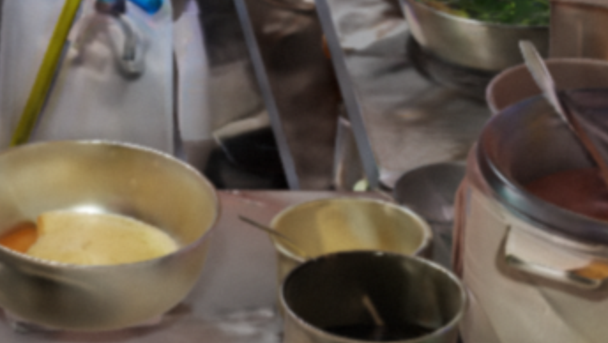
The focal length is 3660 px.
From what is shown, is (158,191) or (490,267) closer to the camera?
(490,267)

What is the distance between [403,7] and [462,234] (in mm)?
625

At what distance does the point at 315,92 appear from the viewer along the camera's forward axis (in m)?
4.099

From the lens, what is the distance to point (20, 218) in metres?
3.115

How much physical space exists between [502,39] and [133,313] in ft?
2.245

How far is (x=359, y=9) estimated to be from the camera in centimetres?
370.0

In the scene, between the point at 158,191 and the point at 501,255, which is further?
the point at 158,191

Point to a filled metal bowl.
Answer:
(98,248)

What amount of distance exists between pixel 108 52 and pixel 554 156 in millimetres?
1573

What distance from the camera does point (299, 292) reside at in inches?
117.13

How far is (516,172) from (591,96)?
0.102m

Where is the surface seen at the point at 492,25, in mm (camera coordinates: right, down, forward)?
(180, -140, 3503)

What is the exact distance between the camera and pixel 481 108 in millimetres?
3504

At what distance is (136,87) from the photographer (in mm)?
4555

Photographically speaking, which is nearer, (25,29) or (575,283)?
(575,283)

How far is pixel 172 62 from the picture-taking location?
4596mm

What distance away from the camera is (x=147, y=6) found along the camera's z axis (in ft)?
14.515

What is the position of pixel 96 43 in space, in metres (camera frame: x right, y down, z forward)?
(-0.257, -0.159, 4.540)
